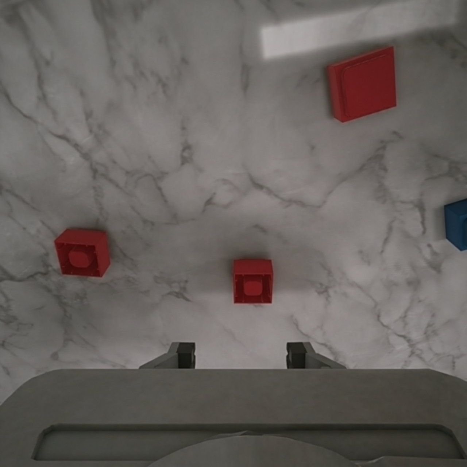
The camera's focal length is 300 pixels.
* **the red block at pixel (x=78, y=255) L/R of the jaws:** left
* **Fingers up or down in cam image for the red block at pixel (x=78, y=255):** up
* **sideways and up-down end effector shift to point (x=444, y=277):** right by 7 inches and up by 1 inch
* **vertical end effector jog to point (x=383, y=124) in wrist frame:** up by 6 inches
